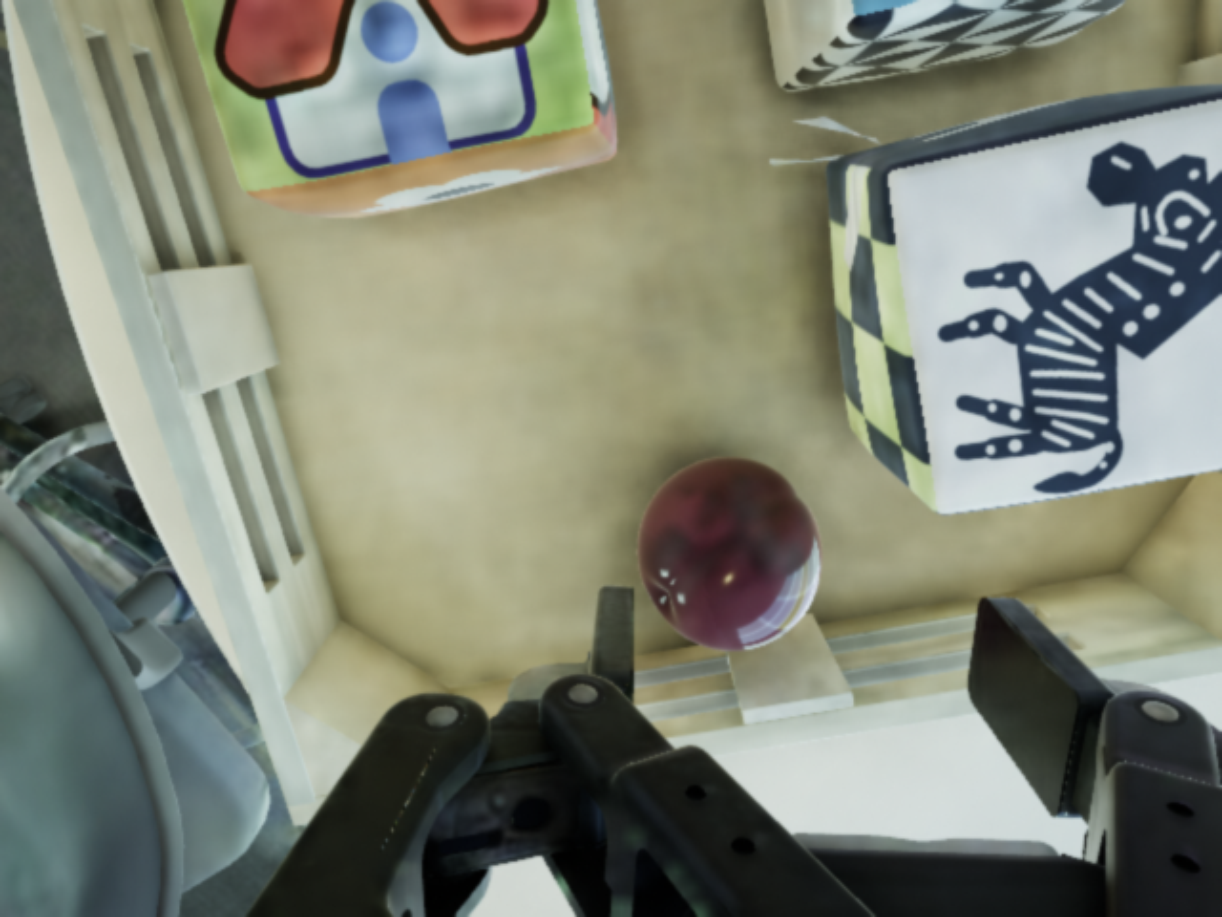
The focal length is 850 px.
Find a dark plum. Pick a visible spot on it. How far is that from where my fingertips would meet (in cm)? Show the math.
Where the fingertips would meet: at (793, 626), depth: about 17.0 cm
Dark plum: at (751, 522), depth: about 22.5 cm
Forward = object depth - fingertip depth = 22.5 - 17.0 = 5.5 cm
Right of the fingertips: about 0.1 cm
Down from the fingertips: about -1.7 cm
Total distance = sqrt(forward^2 + right^2 + down^2) = sqrt(5.5^2 + 0.1^2 + (-1.7)^2) = 5.8 cm
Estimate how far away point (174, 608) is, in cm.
114.2
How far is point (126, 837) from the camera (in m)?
0.535
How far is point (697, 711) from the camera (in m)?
0.256
